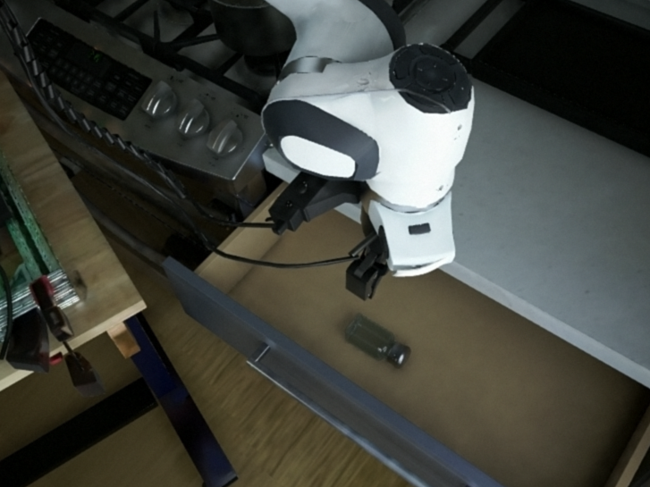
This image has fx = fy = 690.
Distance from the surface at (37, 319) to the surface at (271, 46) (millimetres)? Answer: approximately 526 mm
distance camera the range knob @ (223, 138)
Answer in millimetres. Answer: approximately 1019 mm
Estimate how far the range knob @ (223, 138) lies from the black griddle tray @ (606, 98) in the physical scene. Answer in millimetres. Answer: approximately 567 mm
